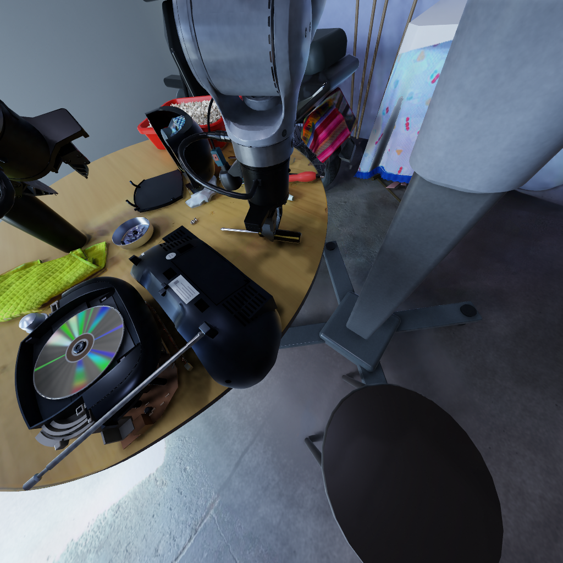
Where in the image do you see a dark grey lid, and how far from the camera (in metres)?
(171, 188), 0.540 metres

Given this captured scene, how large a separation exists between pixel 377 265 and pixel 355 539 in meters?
0.522

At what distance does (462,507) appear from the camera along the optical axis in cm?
36.7

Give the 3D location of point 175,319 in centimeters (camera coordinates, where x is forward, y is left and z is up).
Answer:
(24.3, 13.1, -4.7)

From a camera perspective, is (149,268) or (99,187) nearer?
(149,268)

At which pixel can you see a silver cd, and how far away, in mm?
[90, 328], 275 mm

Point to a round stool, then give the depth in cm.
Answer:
(401, 459), 41.0 cm

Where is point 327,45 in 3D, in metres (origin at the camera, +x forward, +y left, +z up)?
(0.874, -0.206, 1.049)

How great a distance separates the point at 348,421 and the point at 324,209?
0.485 metres

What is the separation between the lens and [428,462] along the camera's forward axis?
403mm

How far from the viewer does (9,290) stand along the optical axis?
0.399 metres

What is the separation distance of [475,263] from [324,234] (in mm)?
1229

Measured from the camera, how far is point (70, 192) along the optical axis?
2.057 ft

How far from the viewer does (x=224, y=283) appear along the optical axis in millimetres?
253

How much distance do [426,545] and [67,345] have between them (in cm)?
67.5

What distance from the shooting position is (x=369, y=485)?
1.305ft

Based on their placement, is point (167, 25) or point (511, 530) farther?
point (167, 25)

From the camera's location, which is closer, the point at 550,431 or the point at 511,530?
the point at 511,530

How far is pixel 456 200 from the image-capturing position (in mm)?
251

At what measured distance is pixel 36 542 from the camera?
2.548 ft
